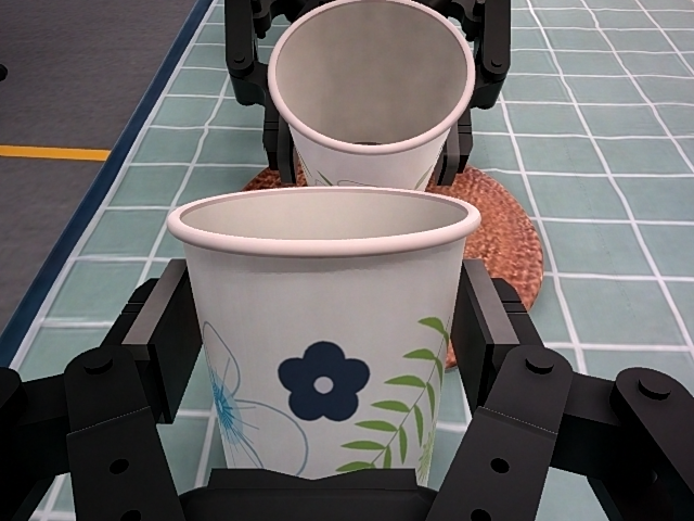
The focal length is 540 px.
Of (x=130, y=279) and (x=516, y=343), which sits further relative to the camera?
(x=130, y=279)

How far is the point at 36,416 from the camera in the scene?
9.6 cm

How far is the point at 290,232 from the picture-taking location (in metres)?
0.16

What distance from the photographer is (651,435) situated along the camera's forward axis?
85 mm

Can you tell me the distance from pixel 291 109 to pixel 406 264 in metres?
0.13

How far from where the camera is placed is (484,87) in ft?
0.79

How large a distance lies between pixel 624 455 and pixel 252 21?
0.763 ft

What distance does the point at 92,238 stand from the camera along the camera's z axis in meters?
0.27

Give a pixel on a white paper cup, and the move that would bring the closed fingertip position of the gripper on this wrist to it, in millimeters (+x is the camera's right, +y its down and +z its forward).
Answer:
[317,287], offset (0, -3, -43)

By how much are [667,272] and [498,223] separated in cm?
7.9

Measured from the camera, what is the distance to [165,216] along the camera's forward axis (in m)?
0.28

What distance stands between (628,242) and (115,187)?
269mm

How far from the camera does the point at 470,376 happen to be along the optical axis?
121 millimetres

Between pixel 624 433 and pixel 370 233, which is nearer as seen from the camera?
pixel 624 433

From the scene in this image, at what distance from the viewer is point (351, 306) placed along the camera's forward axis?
103 mm

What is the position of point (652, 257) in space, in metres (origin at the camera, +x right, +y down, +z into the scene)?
(0.144, -0.001, 0.255)

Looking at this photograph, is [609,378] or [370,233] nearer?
[370,233]

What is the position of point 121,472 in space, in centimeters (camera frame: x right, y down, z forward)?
(-3.1, 2.9, 7.3)
